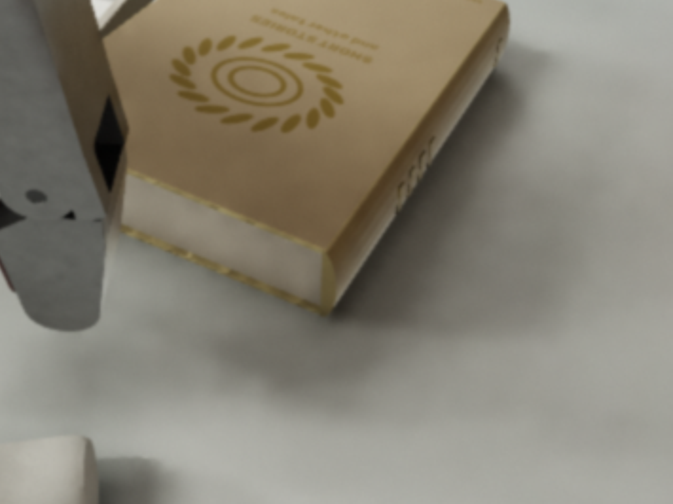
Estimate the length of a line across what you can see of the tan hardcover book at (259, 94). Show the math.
True span ≈ 16.4 cm
Endpoints: (111, 33), (428, 165)
Span in the image = √((428 − 111)² + (165 − 33)²) = 343 px
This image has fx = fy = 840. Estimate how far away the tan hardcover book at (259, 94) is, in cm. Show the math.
Distance from the camera = focal length × true span ÷ span in the image = 840 × 16.4 ÷ 343 = 40.2 cm
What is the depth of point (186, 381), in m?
0.332
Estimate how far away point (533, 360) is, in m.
0.360
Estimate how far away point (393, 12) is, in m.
0.451
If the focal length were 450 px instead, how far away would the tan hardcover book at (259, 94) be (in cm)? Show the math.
Distance from the camera = focal length × true span ÷ span in the image = 450 × 16.4 ÷ 343 = 21.5 cm
